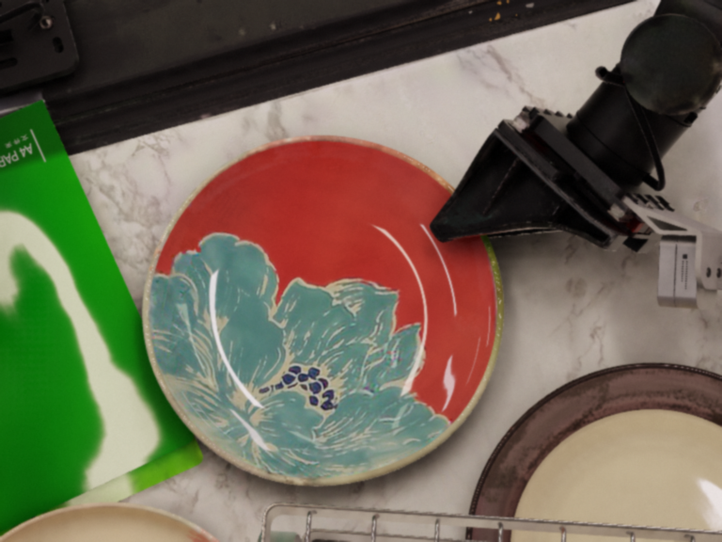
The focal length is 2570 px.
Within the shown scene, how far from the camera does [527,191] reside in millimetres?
1528

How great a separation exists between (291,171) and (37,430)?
8.76 inches

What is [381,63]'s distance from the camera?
1630 millimetres

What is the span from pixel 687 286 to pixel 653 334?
10.4 centimetres

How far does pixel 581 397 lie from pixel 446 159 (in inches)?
7.03

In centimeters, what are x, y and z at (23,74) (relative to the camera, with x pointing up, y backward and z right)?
(12.3, -160.8, -21.1)

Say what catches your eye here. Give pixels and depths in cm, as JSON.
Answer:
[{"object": "silver metal dish rack", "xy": [604, 532], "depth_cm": 119.4}, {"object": "red teal flower plate", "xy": [358, 300], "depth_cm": 157.5}]

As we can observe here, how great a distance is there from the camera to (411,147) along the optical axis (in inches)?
63.30

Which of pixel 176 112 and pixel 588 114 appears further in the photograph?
pixel 176 112

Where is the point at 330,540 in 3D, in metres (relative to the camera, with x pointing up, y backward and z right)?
(-0.158, -1.502, -0.018)

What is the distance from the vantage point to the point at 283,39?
64.20 inches

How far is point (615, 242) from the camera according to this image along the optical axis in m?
1.491

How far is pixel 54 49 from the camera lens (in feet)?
5.286

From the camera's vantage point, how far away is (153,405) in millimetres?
1570

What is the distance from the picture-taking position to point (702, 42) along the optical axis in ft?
4.643

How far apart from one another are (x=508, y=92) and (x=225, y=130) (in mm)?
180
